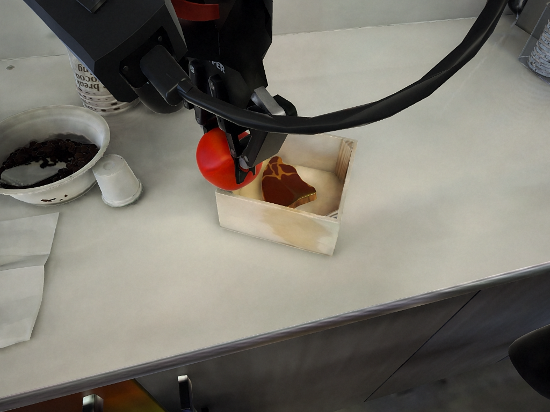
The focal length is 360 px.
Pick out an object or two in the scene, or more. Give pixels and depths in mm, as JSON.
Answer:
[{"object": "white bowl", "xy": [37, 129], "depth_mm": 466}, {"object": "red toy", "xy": [216, 166], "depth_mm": 305}, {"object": "clear cup holder", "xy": [527, 60], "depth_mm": 680}, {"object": "small white coffee pod", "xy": [122, 177], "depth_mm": 410}, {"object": "metal utensil", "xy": [29, 177], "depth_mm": 412}]

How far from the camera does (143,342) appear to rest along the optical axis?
0.333 meters

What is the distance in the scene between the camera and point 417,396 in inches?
43.10

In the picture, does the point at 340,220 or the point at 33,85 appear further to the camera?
the point at 33,85

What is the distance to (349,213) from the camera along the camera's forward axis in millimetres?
440

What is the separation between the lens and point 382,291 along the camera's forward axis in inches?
14.75

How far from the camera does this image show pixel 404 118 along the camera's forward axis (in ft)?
1.867

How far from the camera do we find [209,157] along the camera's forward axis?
308 mm

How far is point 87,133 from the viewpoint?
0.474 m

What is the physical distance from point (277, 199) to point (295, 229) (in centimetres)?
6.2

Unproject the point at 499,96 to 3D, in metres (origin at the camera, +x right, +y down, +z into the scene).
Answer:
(0.389, -0.191, 0.618)

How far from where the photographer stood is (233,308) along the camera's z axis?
1.172ft

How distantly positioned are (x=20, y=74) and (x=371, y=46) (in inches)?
25.60

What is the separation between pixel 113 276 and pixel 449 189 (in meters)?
0.424

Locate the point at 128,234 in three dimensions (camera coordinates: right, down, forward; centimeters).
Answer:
(-16.8, 3.3, 41.0)

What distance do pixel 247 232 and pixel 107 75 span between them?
29.0 cm

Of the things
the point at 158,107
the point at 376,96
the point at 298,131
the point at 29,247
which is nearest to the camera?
the point at 298,131

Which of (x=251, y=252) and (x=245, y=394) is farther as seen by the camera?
(x=245, y=394)
